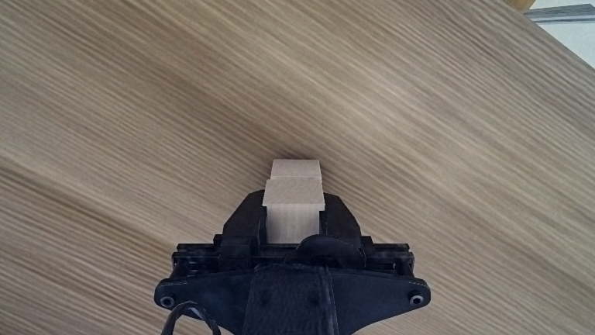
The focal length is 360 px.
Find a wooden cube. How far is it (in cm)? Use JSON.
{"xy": [288, 165], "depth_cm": 21.3}
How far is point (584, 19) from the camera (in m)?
0.535
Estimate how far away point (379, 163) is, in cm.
22.6
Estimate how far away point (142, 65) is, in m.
0.206
